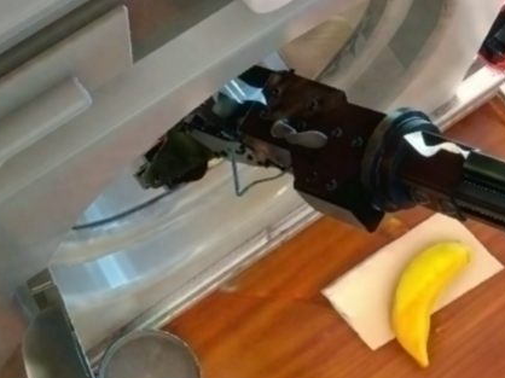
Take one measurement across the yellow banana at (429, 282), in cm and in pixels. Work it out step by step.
True size ≈ 8.0 cm
Endpoints: (403, 347), (446, 242)
Size in pixels = sqrt((446 - 403)^2 + (347 - 242)^2) = 113 px
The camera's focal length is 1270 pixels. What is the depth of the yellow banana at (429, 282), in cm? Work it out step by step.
Depth = focal length * true size / size in pixels = 1270 * 8.0 / 113 = 89.9 cm
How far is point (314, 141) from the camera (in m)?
0.589
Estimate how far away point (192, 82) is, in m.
0.535
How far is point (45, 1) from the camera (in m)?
0.429
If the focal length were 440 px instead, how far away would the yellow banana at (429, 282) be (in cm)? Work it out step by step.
Depth = focal length * true size / size in pixels = 440 * 8.0 / 113 = 31.2 cm
